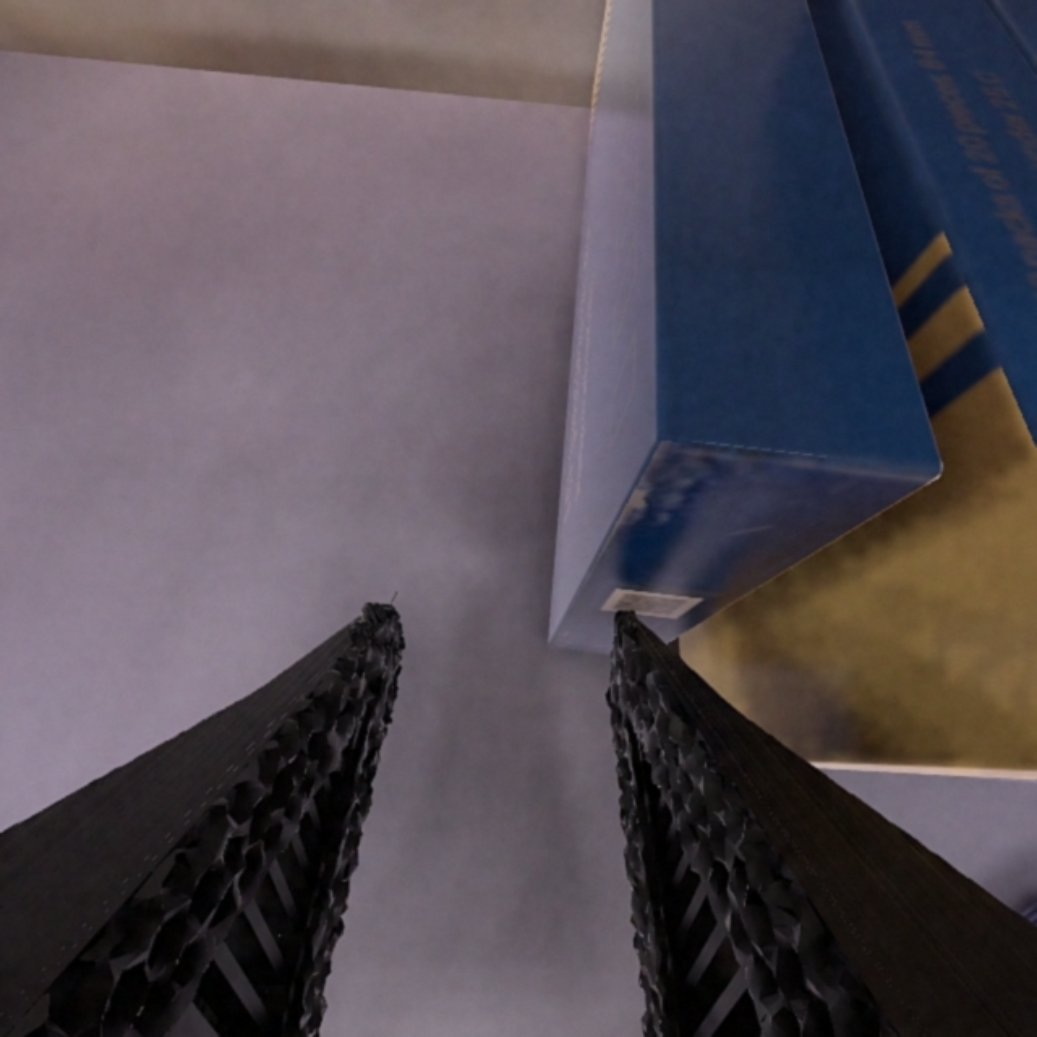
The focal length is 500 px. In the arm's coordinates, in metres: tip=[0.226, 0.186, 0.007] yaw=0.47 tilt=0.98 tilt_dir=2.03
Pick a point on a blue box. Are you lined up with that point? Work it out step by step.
Blue box: pixel (705, 117)
Spot straight below the gripper: (501, 663)
Offset right in the picture: about 0.023 m
Offset up in the picture: about 0.058 m
Picture right, in the arm's axes = (cos(yaw), sin(yaw)) = (cos(0.47), sin(0.47)) = (0.892, 0.453)
Picture up, in the arm's axes = (-sin(yaw), cos(yaw)) = (-0.453, 0.892)
Move = offset right * picture right + offset up * picture up = 0.023 * (0.892, 0.453) + 0.058 * (-0.453, 0.892) = (-0.006, 0.062) m
Target = tip + move = (0.226, 0.186) + (-0.006, 0.062) = (0.220, 0.248) m
Distance to move = sqrt((-0.006)^2 + 0.062^2) = 0.062 m
Lined up (within 0.02 m)? 0.062 >= 0.02, so no
